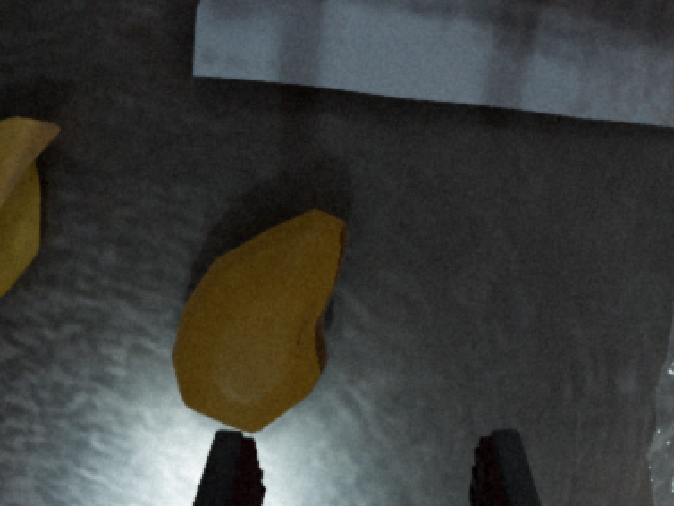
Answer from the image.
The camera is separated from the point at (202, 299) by 14.2cm.
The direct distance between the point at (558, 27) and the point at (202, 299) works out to 11.6cm.
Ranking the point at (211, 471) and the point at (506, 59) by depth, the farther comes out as the point at (506, 59).
